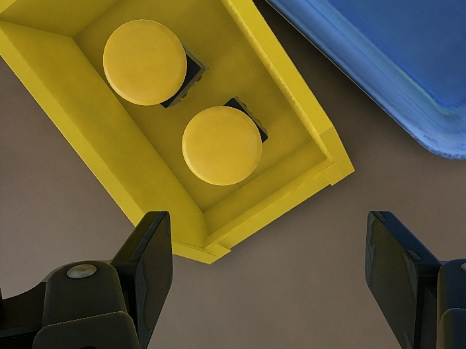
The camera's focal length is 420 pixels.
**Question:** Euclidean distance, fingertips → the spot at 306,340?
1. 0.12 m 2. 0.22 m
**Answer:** 2. 0.22 m

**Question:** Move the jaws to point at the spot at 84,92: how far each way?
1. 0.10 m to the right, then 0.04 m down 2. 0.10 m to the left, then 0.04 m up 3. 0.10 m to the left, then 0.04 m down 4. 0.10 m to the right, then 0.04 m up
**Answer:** 2. 0.10 m to the left, then 0.04 m up

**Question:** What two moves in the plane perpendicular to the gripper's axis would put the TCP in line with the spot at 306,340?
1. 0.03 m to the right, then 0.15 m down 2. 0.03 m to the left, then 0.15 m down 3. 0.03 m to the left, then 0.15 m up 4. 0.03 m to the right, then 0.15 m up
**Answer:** 1. 0.03 m to the right, then 0.15 m down

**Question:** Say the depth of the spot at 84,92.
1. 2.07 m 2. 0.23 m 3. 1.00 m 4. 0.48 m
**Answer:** 2. 0.23 m

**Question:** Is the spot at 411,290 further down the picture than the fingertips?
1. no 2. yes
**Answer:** 2. yes

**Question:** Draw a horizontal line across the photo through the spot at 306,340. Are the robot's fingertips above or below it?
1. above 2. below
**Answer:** 1. above

